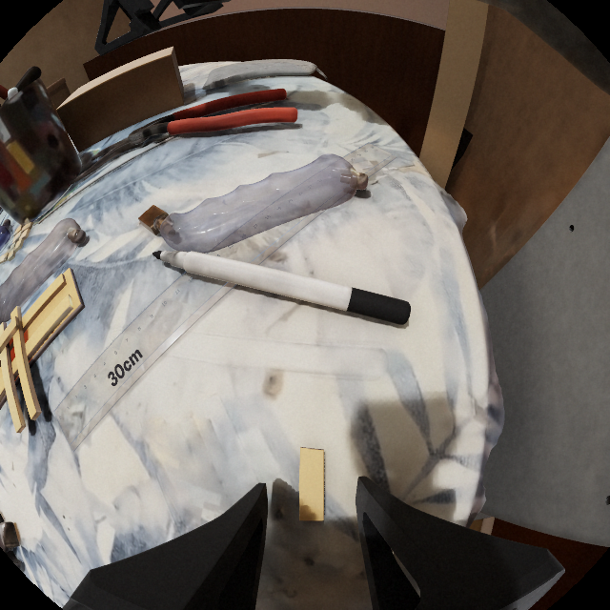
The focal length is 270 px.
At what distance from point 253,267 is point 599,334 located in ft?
0.574

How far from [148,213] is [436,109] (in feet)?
3.395

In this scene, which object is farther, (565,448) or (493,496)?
(493,496)

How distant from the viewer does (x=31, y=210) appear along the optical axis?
0.532 ft

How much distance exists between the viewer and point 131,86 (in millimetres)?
200

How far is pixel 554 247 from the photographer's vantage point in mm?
107

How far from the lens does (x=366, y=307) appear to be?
0.123m

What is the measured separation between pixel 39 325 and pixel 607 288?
0.332 m

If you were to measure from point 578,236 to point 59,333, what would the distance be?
316mm

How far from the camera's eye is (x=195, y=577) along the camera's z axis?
0.026 meters

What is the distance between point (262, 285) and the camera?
12.8 centimetres

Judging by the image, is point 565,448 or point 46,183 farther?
point 46,183

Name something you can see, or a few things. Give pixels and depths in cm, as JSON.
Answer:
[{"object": "plain brown box", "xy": [157, 71], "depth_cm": 20.0}, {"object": "clear ruler", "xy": [97, 378], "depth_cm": 11.3}, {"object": "translucent glass cutter", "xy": [270, 210], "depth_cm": 14.1}, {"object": "large mosaic container", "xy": [39, 175], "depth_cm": 14.8}, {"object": "long grey strip", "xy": [252, 71], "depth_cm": 28.1}, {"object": "tan block", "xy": [307, 504], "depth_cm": 9.1}]

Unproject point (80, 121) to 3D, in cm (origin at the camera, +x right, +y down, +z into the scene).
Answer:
(-28.9, -23.6, 19.9)

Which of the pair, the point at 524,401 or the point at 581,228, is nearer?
the point at 581,228

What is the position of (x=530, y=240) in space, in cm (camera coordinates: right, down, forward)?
(15.0, -4.3, 13.1)

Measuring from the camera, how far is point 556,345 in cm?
9.9

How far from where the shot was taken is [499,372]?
0.490 feet
